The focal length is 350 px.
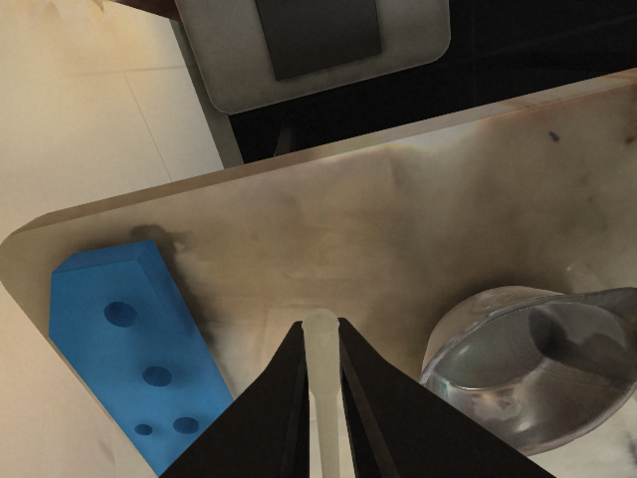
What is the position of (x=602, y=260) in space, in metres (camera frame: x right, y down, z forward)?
(0.120, 0.009, 0.149)

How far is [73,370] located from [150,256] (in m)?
0.082

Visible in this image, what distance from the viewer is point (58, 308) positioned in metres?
0.127

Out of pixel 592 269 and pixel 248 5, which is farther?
pixel 248 5

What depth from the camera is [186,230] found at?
5.22 inches

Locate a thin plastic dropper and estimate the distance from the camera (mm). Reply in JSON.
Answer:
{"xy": [318, 369], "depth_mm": 105}

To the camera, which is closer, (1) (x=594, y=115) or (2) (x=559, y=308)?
(1) (x=594, y=115)

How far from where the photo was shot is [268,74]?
647mm

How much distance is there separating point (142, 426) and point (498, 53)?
0.995m

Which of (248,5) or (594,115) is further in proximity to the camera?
(248,5)

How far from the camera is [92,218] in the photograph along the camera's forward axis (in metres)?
0.129

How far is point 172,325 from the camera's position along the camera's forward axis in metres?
0.133

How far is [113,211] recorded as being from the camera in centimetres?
12.8

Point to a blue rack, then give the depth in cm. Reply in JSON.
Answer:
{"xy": [132, 373], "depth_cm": 14.3}

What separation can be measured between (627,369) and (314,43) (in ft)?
2.090

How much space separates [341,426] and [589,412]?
4.52 inches

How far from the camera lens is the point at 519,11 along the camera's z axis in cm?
80.1

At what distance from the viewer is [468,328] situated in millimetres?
125

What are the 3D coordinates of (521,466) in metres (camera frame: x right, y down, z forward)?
(0.025, 0.029, 0.044)
